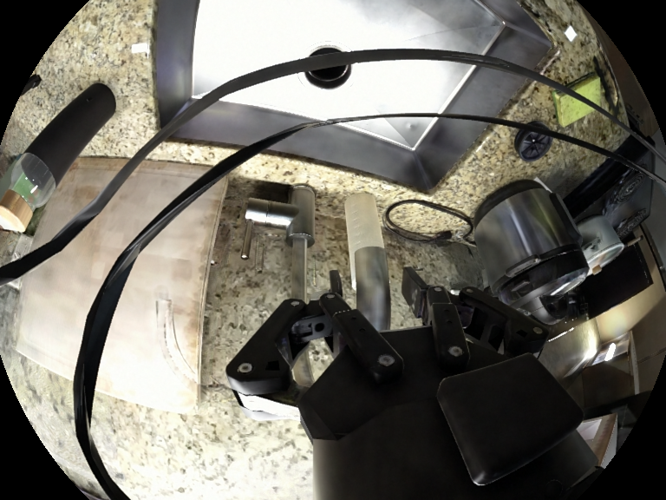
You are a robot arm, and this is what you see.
Depth-wise, along the approach, the black bottle at (89, 127) lies in front of the fingers by 2.5 inches.
To line the gripper up with the faucet at (257, 218), it should move 5.4 inches left and 0.3 inches up.
Aligning the claw with the black bottle at (89, 127) in the gripper frame takes 13.6 inches left and 6.9 inches up.
Moving straight along its axis, the tool tip reaches the level of the faucet at (257, 218) after 8.2 inches.
The cookware at (523, 292) sits 14.3 inches from the gripper's fingertips.
To line the gripper up with point (287, 187), it should move 3.9 inches left and 2.0 inches up.
